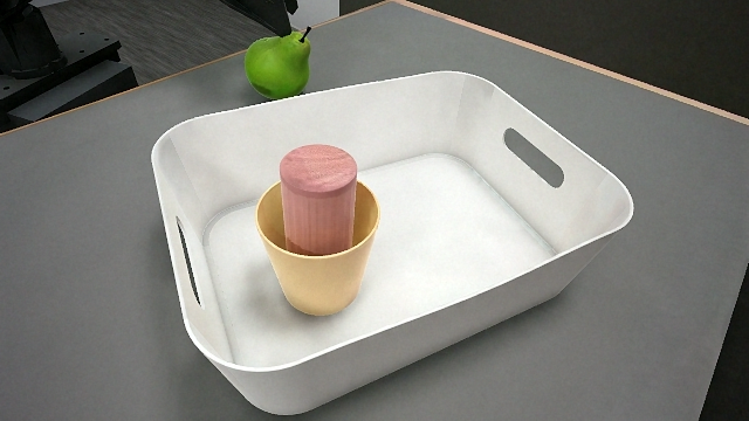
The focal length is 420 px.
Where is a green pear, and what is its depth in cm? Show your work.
Position in the image: (284, 55)
Edge pixels: (247, 75), (308, 59)
Apparent size = √((308 - 247)² + (75 - 59)²) = 63 px
Physical size ≈ 6.9 cm
Distance = focal length · physical size / apparent size = 420 · 6.9 / 63 = 46.0 cm
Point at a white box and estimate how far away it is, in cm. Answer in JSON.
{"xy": [451, 254], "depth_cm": 34.2}
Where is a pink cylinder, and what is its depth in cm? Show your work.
Position in the image: (315, 192)
Edge pixels: (282, 199), (355, 199)
Apparent size = 355 - 282 = 73 px
Physical size ≈ 4.2 cm
Distance = focal length · physical size / apparent size = 420 · 4.2 / 73 = 24.2 cm
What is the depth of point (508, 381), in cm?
27.2
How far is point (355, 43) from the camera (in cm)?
61.9
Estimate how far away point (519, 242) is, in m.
0.36
